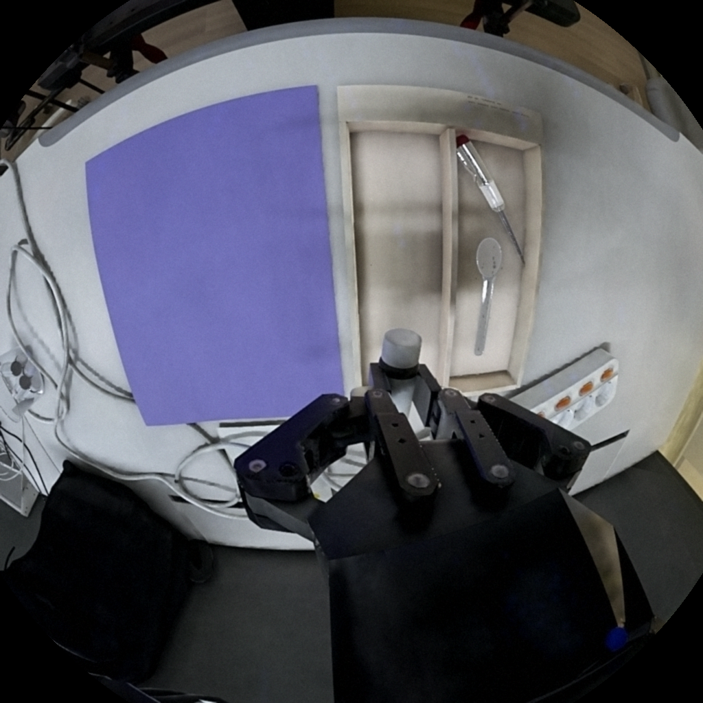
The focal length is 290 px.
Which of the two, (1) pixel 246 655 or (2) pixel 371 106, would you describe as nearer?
(2) pixel 371 106

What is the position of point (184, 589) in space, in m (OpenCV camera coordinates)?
(-0.300, 0.426, 0.324)

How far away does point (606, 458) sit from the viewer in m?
0.402

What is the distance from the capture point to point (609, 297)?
258 mm

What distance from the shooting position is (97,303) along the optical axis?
235 millimetres

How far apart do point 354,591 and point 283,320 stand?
0.237 metres

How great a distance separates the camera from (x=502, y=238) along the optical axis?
0.755 feet

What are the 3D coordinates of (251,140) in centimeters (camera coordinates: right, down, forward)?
(-8.4, -17.8, 18.6)

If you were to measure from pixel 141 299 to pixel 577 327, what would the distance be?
49.4 centimetres

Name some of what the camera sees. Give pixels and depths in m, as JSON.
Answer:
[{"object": "clear screwdriver", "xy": [497, 202], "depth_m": 0.204}, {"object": "purple sheet", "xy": [217, 270], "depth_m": 0.232}, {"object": "light grey cable", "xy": [67, 360], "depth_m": 0.237}, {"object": "power strip cord", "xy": [199, 452], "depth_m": 0.310}, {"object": "clear plastic spoon", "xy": [486, 252], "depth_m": 0.233}]

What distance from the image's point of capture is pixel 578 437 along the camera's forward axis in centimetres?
8.7

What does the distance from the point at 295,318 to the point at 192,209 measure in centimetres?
14.2

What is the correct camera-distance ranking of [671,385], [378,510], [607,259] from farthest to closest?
1. [671,385]
2. [607,259]
3. [378,510]

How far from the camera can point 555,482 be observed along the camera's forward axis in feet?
0.235

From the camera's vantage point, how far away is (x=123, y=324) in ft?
0.807

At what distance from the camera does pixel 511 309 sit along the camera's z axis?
0.261 metres

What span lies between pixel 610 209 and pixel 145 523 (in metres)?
0.845

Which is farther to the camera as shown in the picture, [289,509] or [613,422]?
[613,422]
